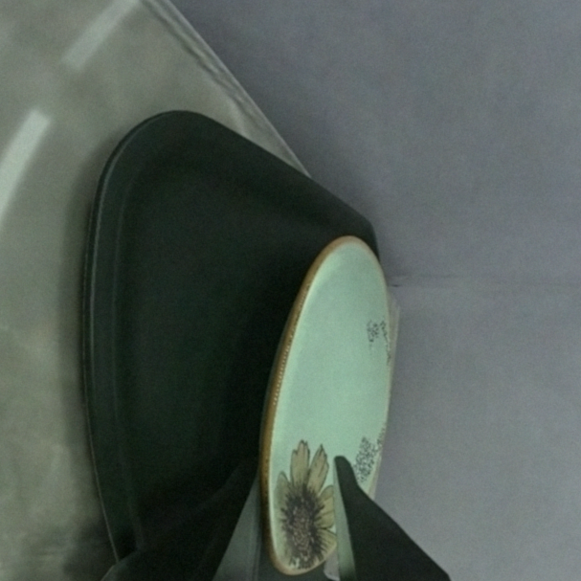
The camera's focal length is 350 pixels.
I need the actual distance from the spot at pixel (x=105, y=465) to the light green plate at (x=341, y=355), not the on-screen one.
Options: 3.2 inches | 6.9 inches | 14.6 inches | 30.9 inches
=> 6.9 inches
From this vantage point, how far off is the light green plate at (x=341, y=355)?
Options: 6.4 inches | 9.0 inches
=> 9.0 inches
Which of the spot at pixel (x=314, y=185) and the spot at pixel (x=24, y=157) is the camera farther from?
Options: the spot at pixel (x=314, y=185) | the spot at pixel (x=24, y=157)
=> the spot at pixel (x=314, y=185)
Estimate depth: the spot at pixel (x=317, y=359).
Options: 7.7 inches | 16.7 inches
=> 7.7 inches
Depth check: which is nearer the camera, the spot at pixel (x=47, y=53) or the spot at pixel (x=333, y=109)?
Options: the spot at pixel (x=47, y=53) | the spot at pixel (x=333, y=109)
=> the spot at pixel (x=47, y=53)
